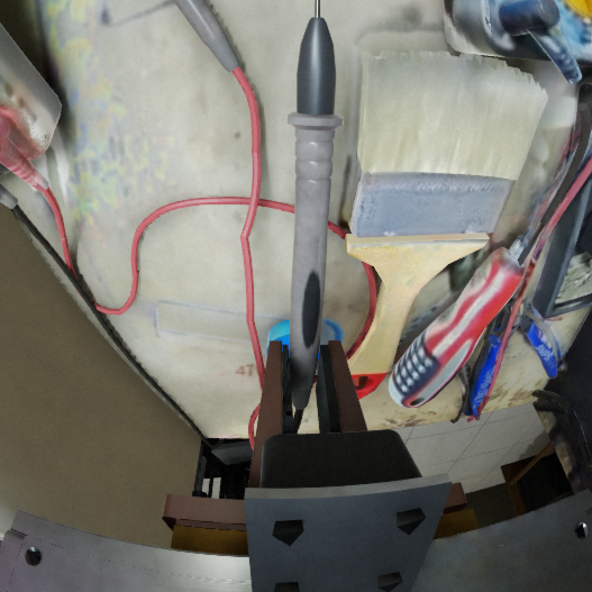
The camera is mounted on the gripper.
The distance from the fingertips to the paint brush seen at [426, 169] is 0.09 meters.
Seen from the wrist camera, the red multimeter lead wire seen at [256, 160] sits off the gripper axis vertically, at 0.06 meters up.
The side of the gripper that the red multimeter lead wire seen at [256, 160] is on is the left.
The approach-axis offset between the TCP and the red multimeter lead wire seen at [256, 160] is 0.05 meters.
